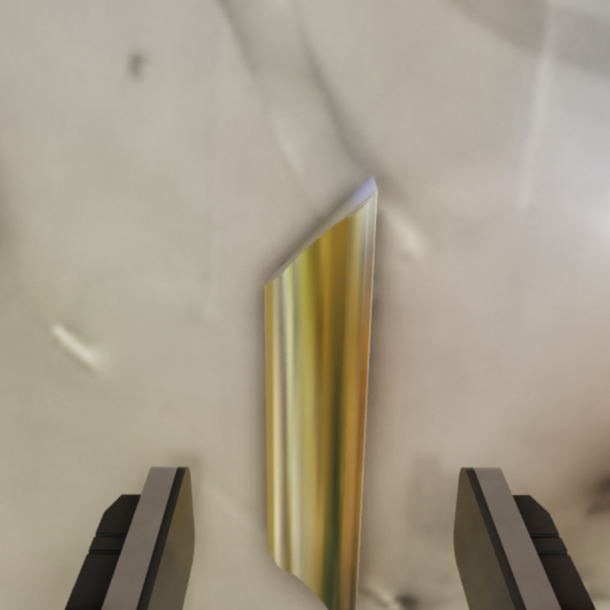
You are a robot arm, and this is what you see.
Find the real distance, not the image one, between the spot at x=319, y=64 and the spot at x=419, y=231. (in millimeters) ~41 millimeters
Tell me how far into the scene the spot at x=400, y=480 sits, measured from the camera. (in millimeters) ~185 millimeters
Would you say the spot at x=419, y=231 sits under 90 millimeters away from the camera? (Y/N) N
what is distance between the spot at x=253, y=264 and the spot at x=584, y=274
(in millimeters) ~74 millimeters
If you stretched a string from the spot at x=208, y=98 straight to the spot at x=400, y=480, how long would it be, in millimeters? ~104 millimeters
